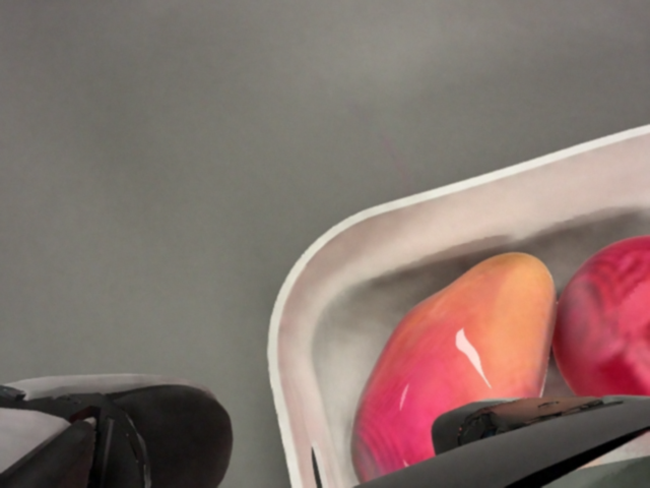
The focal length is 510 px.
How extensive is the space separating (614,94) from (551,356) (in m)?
0.142

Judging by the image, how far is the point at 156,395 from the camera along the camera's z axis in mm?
99

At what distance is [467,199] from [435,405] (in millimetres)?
75

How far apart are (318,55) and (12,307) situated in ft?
0.660

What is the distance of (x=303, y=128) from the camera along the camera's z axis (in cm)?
26.5

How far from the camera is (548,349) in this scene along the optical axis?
0.205 m

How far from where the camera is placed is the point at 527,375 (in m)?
0.190

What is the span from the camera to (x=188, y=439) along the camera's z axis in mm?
97

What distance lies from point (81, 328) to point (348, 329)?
0.428 feet

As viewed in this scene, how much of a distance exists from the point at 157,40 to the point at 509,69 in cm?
18.9

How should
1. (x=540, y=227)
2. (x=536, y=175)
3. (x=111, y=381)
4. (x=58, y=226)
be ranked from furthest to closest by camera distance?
(x=58, y=226), (x=540, y=227), (x=536, y=175), (x=111, y=381)

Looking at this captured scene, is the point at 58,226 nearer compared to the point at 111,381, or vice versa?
the point at 111,381

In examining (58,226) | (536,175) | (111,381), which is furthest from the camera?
(58,226)

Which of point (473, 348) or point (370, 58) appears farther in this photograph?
point (370, 58)

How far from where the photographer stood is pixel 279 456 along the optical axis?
0.238 metres

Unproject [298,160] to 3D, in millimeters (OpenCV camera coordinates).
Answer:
(-14, -43, 262)

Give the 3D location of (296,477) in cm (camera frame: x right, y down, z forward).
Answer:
(-0.8, 6.8, 14.8)

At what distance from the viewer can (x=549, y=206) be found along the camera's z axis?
0.691ft

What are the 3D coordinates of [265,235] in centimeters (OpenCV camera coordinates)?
(-3.0, -0.4, 25.6)

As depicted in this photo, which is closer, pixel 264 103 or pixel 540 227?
pixel 540 227

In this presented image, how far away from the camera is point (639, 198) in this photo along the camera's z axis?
231 millimetres

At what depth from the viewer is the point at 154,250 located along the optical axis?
0.835 feet

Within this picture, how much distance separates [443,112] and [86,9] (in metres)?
0.201
